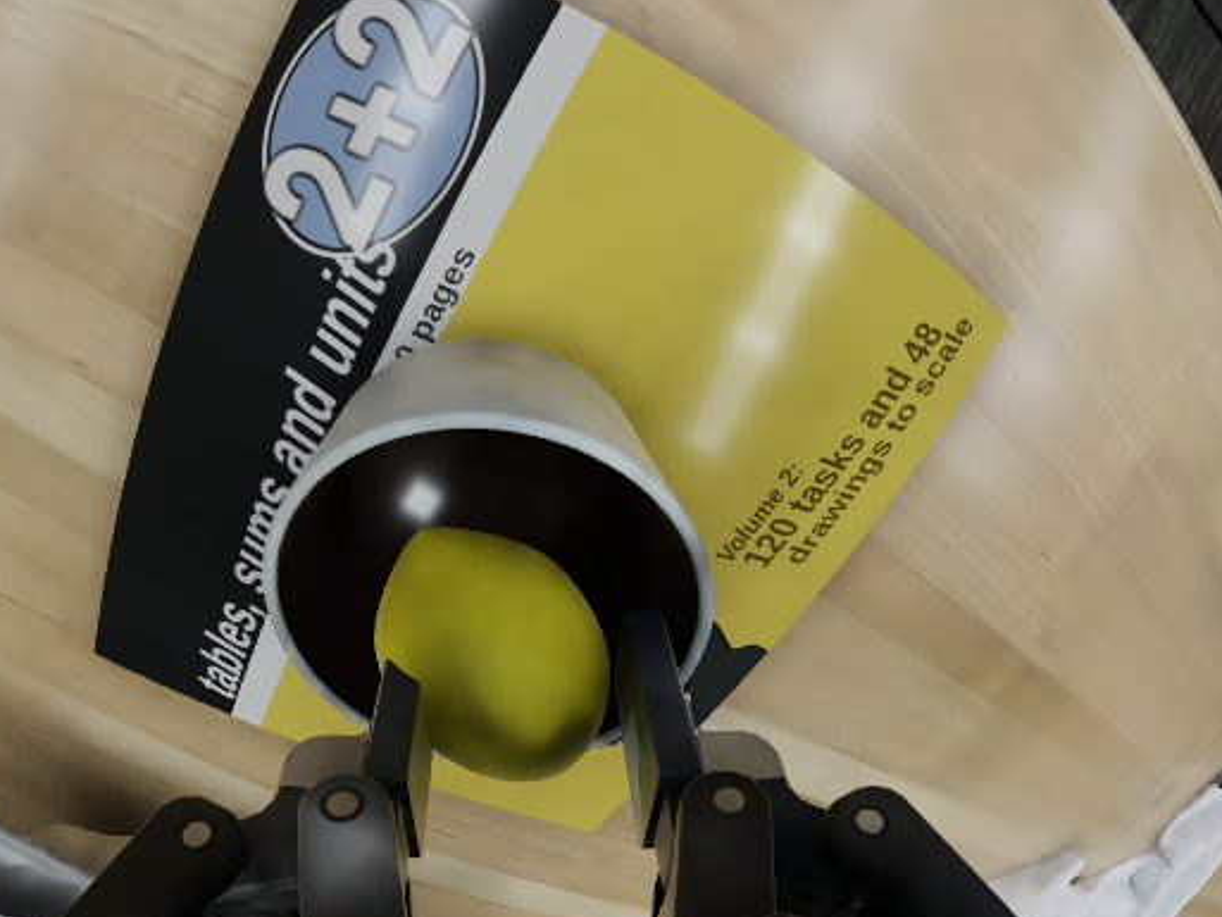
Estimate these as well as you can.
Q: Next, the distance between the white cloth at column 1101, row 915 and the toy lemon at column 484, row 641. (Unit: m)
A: 0.650 meters
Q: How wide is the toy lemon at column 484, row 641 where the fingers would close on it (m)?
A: 0.039 meters
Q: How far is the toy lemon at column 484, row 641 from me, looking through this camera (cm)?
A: 10.1 centimeters
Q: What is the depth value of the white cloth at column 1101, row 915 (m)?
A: 0.358 meters
